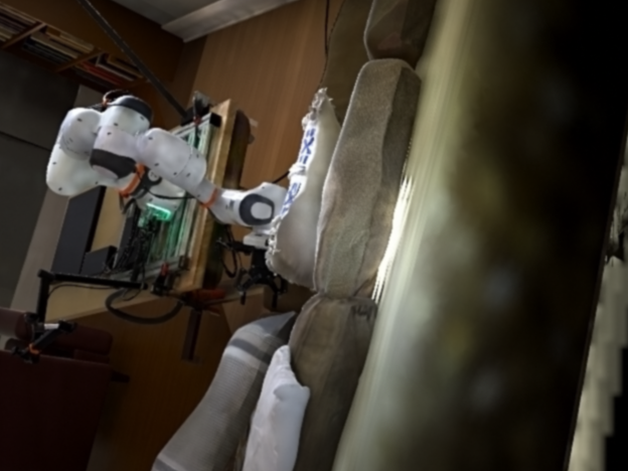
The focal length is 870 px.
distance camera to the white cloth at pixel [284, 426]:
1.67 metres
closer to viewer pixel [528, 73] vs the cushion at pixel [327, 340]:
The cushion at pixel [327, 340]
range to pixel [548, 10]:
2.02 metres
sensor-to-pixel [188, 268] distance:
2.53 metres
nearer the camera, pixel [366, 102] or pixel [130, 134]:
Pixel [366, 102]
